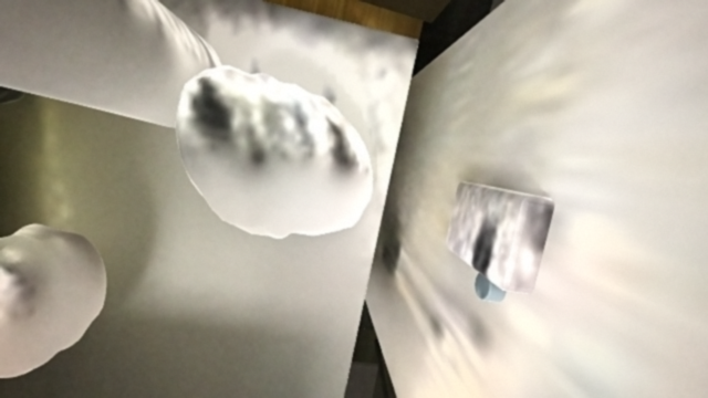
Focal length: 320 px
how far between the surface at (334, 181) and the surface at (131, 115)
In centimetres, please. Digits only.
12.6

how far between the surface at (82, 62) and the surface at (48, 50)
In centimetres, please. Digits only.
1.4

how far between the surface at (175, 86) and the surface at (320, 110)
In centimetres, please. Digits only.
8.4

Give me the depth of the surface at (82, 62). In centimetres, please. Digits only.
11.9

